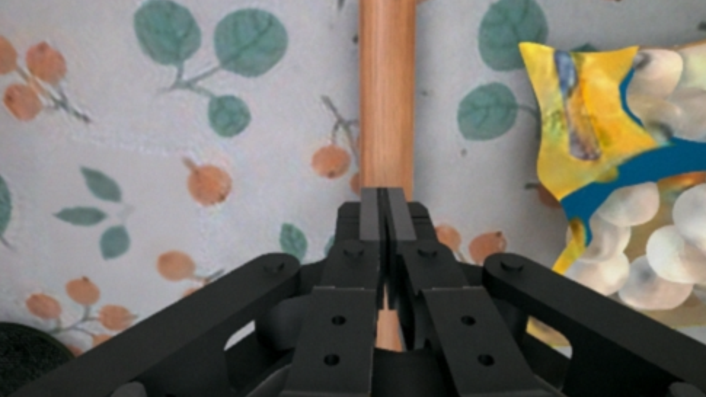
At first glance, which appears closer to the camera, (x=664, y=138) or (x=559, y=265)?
(x=664, y=138)

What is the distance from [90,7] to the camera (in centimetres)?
21.2

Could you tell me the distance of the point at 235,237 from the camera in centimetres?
26.7

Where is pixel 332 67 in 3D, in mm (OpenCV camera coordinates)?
(-10, -65, 223)

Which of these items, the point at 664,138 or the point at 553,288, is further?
the point at 664,138

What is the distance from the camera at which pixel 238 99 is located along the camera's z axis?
230 mm

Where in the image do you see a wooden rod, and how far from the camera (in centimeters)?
[390,147], 21.2 centimeters

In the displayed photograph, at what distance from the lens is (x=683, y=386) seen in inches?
2.74

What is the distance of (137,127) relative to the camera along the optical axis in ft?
0.780

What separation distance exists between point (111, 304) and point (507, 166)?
0.260m

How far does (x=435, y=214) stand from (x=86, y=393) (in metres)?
0.210

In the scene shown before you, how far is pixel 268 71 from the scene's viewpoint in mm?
224

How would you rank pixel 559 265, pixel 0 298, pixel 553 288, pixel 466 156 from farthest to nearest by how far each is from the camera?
pixel 0 298, pixel 466 156, pixel 559 265, pixel 553 288

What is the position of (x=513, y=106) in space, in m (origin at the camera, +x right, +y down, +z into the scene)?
(0.083, -0.047, 0.230)

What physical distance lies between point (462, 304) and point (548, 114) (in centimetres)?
14.0

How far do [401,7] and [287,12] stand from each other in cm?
5.7

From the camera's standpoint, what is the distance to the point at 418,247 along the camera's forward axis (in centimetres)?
10.4

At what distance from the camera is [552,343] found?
0.819 ft
